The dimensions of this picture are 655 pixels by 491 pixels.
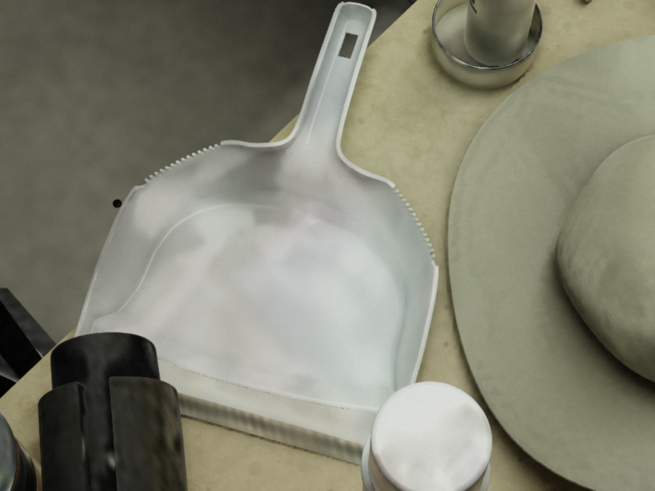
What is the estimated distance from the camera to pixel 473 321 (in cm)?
93.0

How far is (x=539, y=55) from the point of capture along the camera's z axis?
1035 millimetres

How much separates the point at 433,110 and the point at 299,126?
0.411 ft

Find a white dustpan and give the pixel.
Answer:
(253, 234)

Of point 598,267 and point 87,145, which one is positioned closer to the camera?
point 598,267

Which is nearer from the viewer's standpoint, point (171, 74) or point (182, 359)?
point (182, 359)

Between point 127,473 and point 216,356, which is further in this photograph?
point 216,356

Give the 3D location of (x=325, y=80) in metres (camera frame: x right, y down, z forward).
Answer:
(-0.002, -0.126, 0.977)

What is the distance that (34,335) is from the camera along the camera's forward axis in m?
1.63

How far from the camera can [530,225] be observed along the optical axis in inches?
37.57

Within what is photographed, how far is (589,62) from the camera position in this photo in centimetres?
99.0

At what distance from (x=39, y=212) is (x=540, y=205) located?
3.945ft

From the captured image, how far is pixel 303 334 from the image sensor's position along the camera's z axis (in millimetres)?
942

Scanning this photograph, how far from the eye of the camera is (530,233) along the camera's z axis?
951 mm

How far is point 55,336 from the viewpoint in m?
1.92

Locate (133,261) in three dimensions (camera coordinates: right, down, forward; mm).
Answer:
(-145, 12, 954)

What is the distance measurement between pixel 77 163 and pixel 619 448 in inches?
53.33

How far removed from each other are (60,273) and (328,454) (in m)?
1.13
